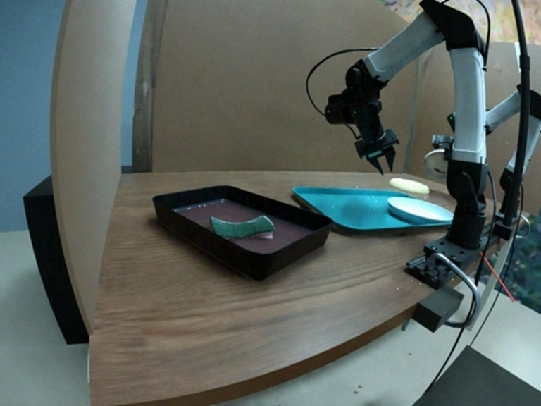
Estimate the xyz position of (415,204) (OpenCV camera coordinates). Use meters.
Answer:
(0.417, 0.005, 0.683)

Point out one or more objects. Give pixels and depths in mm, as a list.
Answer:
- white plate (403, 206): 673 mm
- black tray (261, 261): 284 mm

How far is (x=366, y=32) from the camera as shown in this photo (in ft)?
3.455

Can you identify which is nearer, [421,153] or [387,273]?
[387,273]

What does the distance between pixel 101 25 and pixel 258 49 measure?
0.756 metres

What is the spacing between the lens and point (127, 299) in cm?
23.3

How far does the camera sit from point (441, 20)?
31.3 centimetres

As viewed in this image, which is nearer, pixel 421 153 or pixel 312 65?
pixel 312 65

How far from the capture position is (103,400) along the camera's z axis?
0.121m

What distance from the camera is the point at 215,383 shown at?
0.160m

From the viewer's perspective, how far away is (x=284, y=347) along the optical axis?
0.203 metres

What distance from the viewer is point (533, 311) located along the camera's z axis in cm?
114.6

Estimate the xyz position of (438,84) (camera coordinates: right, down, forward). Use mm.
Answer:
(986, -692, 1234)

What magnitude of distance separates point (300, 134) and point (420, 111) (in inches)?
35.39

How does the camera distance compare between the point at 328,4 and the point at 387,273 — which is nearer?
the point at 387,273

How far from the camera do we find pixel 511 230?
0.432 meters

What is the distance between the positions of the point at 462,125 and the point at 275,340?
0.421 meters

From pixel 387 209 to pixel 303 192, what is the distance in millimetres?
228
